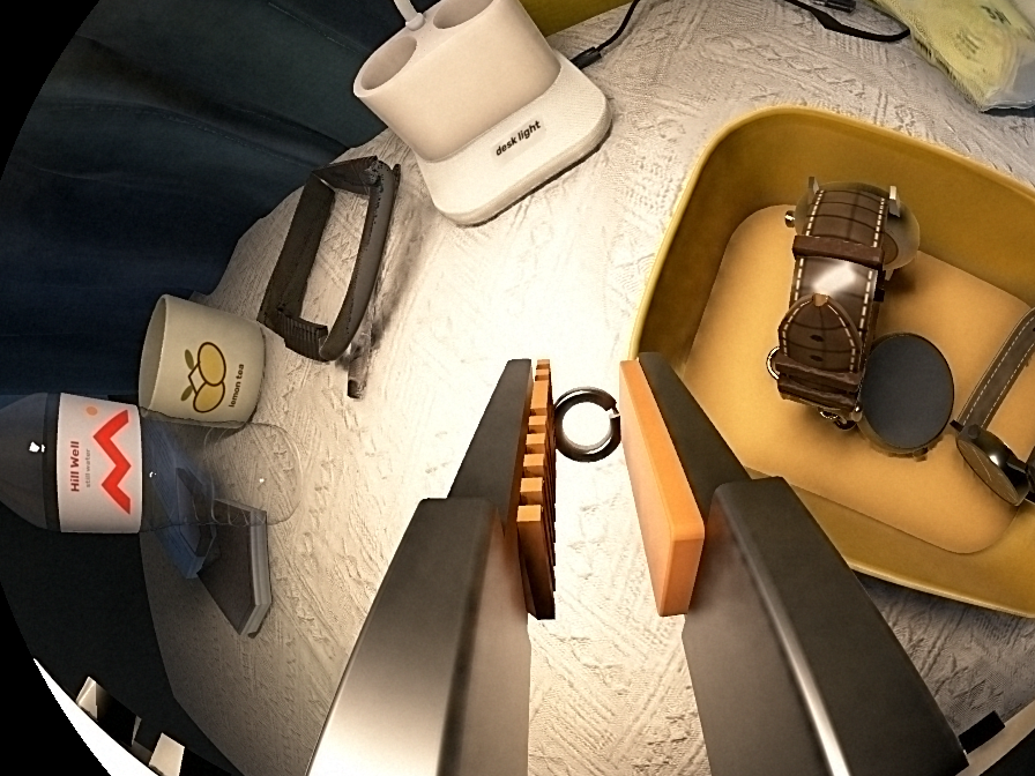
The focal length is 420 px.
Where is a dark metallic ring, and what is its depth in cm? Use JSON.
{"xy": [605, 442], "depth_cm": 7.1}
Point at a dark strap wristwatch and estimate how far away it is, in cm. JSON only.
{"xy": [990, 450], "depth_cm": 7.4}
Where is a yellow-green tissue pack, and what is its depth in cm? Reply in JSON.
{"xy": [933, 61], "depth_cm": 11.3}
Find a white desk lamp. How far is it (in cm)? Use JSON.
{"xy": [542, 118], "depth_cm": 17.8}
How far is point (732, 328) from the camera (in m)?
0.137
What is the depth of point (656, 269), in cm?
10.0
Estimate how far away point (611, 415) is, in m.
0.073
